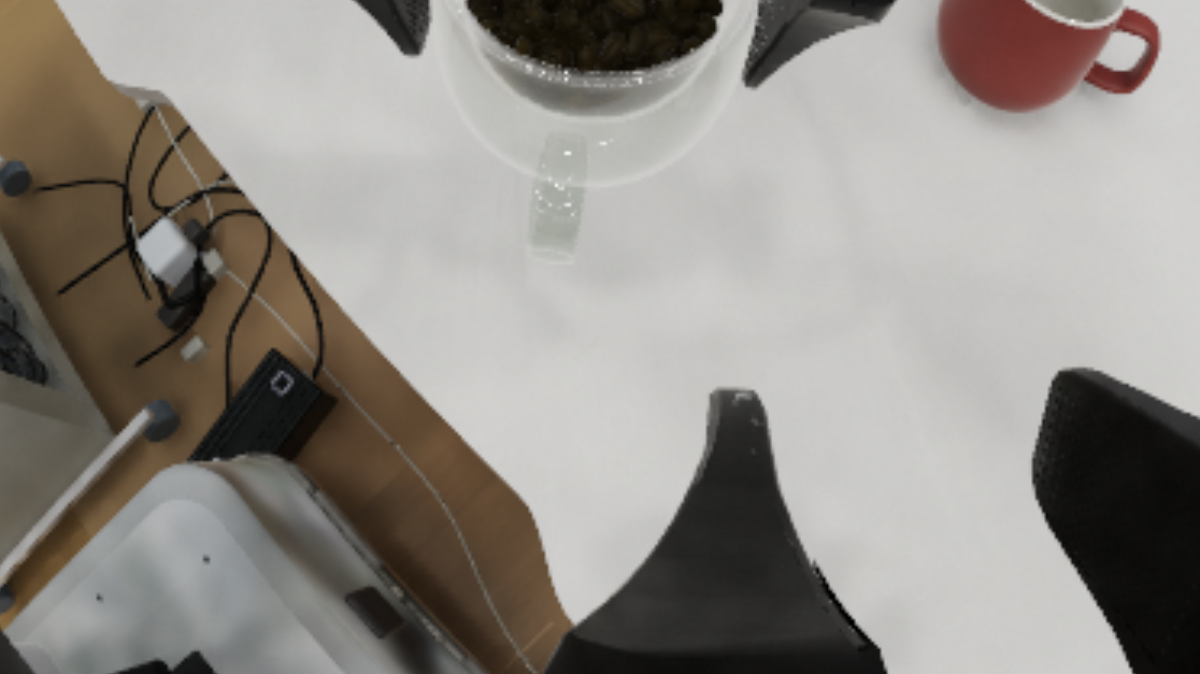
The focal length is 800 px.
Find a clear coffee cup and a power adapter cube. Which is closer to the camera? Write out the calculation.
Clear coffee cup: pixel (598, 140), depth ≈ 21.4 cm
Power adapter cube: pixel (159, 256), depth ≈ 107.8 cm
Comparison: 21.4 < 107.8
Answer: clear coffee cup
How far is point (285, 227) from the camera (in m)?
0.391
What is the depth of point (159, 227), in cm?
109.6
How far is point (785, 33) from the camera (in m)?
0.206
